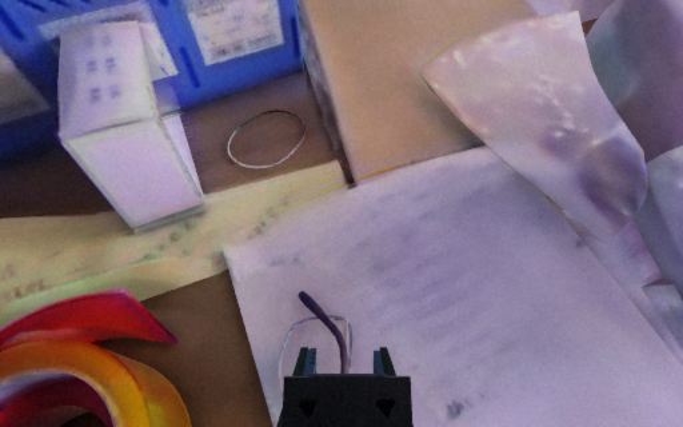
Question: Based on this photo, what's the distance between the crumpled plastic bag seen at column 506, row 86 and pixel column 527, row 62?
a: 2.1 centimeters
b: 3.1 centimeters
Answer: b

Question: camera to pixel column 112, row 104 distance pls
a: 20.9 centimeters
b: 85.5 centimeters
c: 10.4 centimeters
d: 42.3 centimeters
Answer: a

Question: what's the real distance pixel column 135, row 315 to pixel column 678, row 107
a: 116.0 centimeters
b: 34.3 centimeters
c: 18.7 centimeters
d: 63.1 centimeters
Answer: b

